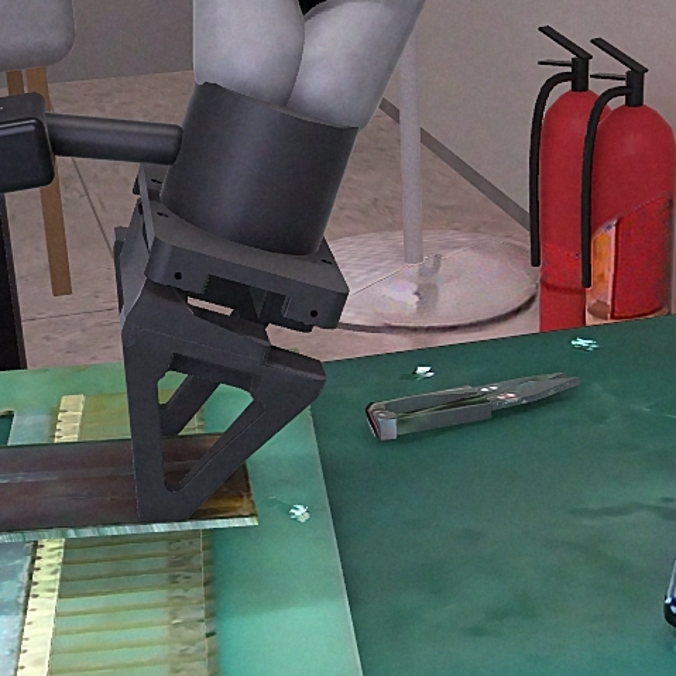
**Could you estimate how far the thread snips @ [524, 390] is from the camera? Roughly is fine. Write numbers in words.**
Seventy-two centimetres

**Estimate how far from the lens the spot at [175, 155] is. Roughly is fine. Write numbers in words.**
Fifty-five centimetres

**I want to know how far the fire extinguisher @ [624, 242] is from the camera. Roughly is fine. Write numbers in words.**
Two hundred fifty-two centimetres

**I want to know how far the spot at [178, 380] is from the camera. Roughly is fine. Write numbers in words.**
Seventy-six centimetres

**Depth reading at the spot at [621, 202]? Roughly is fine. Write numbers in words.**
Two hundred fifty centimetres

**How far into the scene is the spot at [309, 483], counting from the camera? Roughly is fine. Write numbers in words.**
Sixty-five centimetres

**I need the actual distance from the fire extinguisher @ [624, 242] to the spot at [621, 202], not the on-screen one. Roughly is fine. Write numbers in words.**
Six centimetres

